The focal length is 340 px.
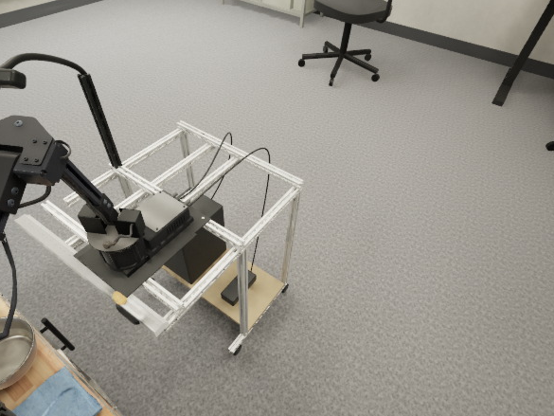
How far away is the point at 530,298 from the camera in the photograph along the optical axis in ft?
4.640

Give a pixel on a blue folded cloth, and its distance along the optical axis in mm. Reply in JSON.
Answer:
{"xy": [54, 395], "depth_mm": 532}

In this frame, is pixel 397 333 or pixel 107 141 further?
pixel 397 333

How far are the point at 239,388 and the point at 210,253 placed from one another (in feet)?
1.531

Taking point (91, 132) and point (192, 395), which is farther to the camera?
point (91, 132)

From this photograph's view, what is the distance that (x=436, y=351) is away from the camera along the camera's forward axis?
1.241 meters

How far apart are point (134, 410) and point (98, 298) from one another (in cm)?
44.8

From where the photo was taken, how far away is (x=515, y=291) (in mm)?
1435

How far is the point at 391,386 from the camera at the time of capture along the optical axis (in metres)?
1.150

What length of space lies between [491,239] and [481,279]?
25.8 cm

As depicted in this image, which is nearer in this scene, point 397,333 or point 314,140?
point 397,333

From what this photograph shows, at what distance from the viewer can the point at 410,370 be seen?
1190 mm

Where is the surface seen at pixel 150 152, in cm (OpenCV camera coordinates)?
(-37.9, -16.7, 100.8)

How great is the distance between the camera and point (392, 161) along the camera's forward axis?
1980 millimetres

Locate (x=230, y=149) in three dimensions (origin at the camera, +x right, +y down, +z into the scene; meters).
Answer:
(-0.137, -0.173, 1.000)

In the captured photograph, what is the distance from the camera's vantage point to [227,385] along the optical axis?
1117mm

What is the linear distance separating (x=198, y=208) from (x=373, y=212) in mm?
912

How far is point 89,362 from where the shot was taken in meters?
1.136
